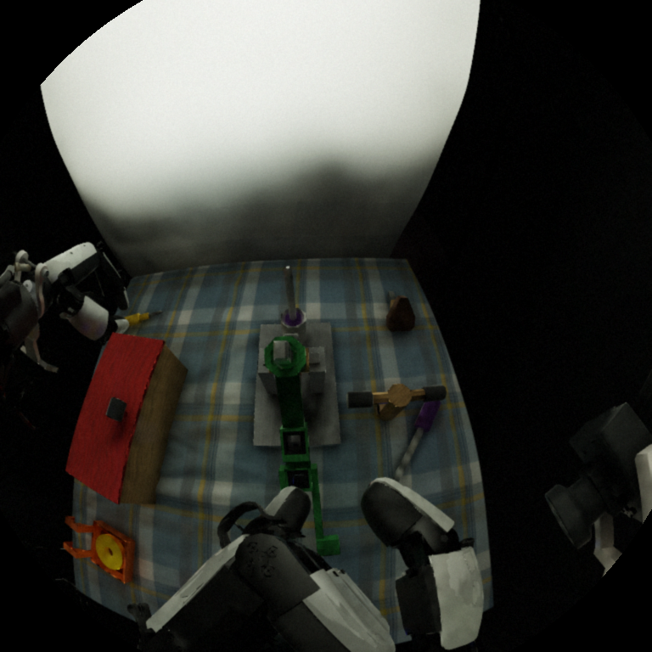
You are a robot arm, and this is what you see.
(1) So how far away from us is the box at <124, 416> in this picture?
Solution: 0.17 meters.
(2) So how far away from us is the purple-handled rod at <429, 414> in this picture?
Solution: 0.24 meters.
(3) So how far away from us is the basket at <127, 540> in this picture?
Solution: 0.14 meters.
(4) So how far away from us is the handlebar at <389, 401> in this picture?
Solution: 0.21 meters.
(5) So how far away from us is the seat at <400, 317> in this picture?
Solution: 0.30 meters.
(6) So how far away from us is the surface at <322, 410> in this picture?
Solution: 0.25 meters.
